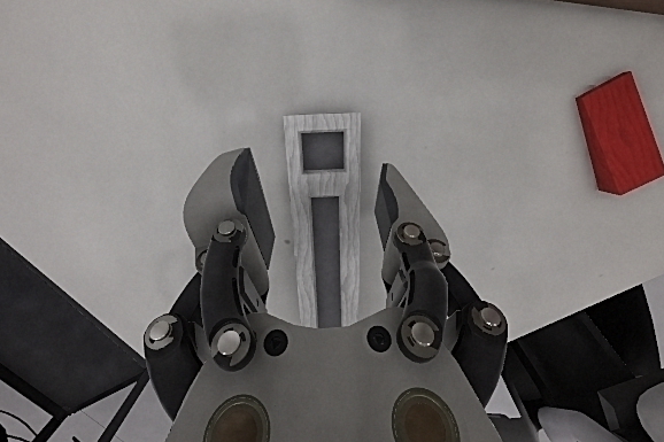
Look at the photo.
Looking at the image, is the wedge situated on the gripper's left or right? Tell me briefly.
Right, judging by the image.

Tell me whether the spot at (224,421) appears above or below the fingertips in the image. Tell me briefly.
In the image, the spot at (224,421) is below the fingertips.

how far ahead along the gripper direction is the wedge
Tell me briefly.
Estimated 0.029 m.

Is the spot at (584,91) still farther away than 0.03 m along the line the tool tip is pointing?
yes

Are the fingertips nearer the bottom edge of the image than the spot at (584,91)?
Yes.

